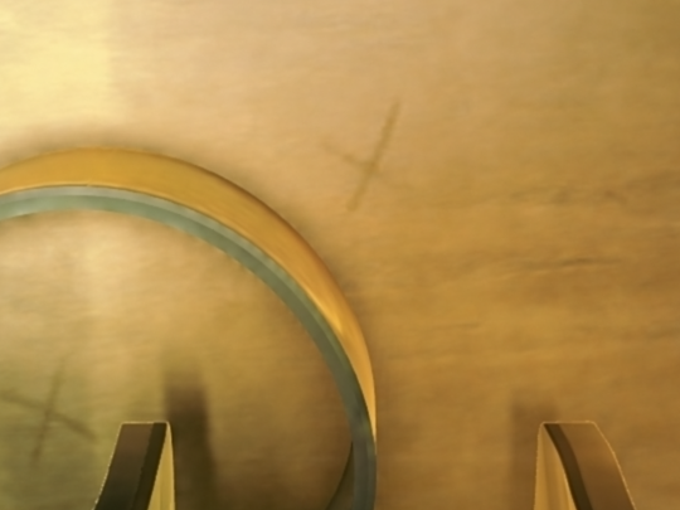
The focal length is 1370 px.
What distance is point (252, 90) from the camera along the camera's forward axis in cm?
21.1

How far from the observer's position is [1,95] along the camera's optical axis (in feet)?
0.68

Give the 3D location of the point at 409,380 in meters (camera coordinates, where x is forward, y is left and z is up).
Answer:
(0.226, -0.011, -0.021)

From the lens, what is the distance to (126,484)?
0.16 m

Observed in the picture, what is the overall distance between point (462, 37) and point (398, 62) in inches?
0.41

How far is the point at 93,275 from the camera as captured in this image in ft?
0.71

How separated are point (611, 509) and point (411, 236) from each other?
7.1 cm

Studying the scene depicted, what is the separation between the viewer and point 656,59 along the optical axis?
0.21 m

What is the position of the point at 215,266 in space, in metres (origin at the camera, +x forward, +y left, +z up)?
(0.218, 0.020, -0.002)

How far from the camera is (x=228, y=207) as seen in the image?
20.0cm

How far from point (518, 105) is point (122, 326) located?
0.07 m

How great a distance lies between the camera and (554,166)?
21.7cm

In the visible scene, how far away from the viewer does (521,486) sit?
0.764ft

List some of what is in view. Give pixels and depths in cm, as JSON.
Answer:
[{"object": "tape roll core", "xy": [215, 208], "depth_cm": 19.6}]
